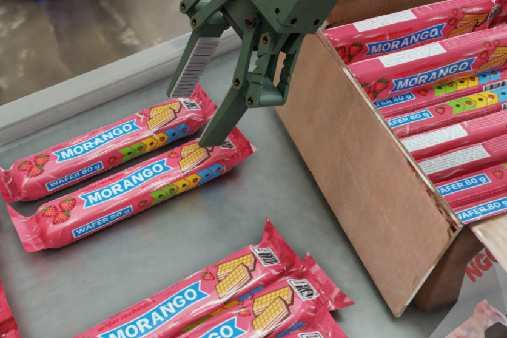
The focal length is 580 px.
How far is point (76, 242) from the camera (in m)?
0.544
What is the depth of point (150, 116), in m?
0.609
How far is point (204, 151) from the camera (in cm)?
57.3
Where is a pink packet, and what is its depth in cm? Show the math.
Position in the image: (376, 76)
Edges: (435, 41), (445, 83)
Span in the image = sqrt((445 - 435)^2 + (83 - 41)^2) = 43 px
Actual span ≈ 4.4 cm
Distance = focal length * actual span / span in the image = 580 * 4.4 / 43 = 59.3 cm
